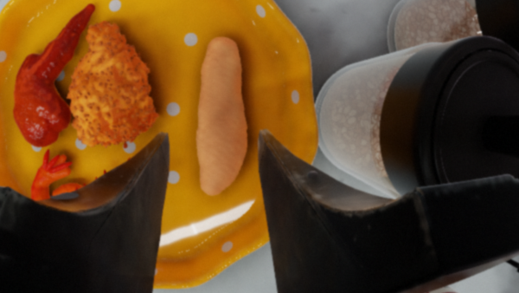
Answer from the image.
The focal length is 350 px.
1. Looking at the picture, what's the actual width of the pale orange sausage at pixel column 212, row 131? Reply in plain English.
My estimate is 0.9 inches.
2. Looking at this picture, how long is the pale orange sausage at pixel column 212, row 131? Reply in plain English.
3.1 inches, roughly.
